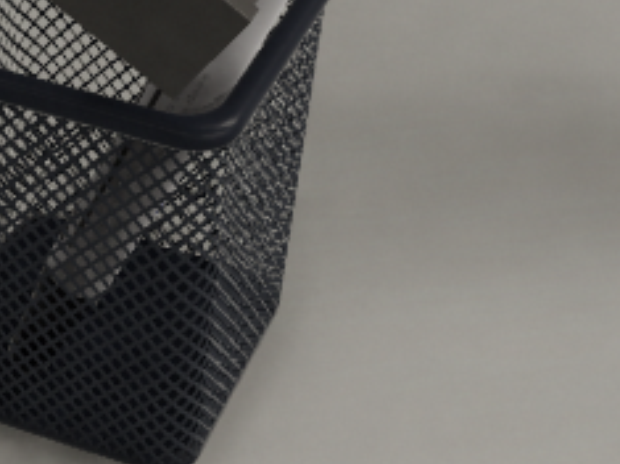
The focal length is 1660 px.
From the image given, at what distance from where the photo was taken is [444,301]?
16.28 inches

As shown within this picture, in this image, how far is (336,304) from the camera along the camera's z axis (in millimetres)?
409

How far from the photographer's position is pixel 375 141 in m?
0.465

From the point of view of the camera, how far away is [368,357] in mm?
395

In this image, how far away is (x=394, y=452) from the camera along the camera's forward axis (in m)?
0.371

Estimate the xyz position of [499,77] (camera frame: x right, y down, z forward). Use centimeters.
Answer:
(5.6, -4.6, 49.8)

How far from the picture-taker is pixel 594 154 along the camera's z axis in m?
0.471

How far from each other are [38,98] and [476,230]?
16.7cm

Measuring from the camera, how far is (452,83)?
0.493 m

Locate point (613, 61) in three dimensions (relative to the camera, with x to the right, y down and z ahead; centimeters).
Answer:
(9.1, -5.2, 51.1)

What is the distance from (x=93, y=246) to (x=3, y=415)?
0.196ft

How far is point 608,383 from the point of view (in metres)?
0.396
